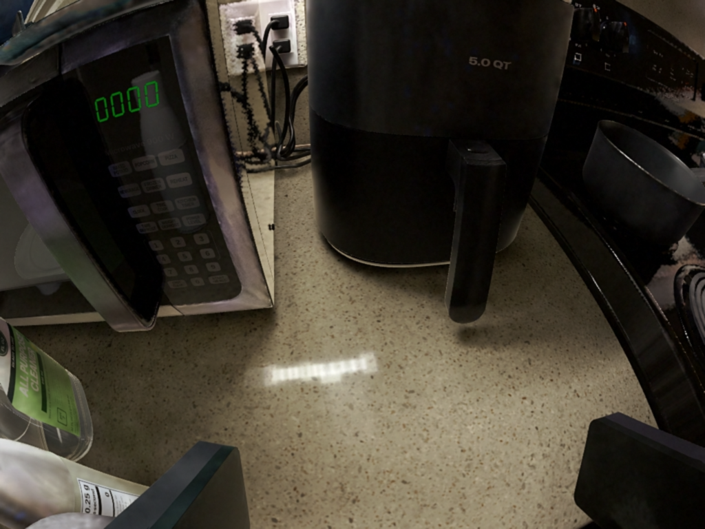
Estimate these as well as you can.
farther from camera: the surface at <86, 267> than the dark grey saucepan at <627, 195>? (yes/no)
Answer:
No
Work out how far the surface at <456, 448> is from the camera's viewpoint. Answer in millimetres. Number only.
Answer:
230
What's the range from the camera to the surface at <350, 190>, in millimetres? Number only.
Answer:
293
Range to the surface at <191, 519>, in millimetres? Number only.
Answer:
29
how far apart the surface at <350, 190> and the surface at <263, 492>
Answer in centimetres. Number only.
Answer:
26.6
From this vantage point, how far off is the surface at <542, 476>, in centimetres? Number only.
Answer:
20.5
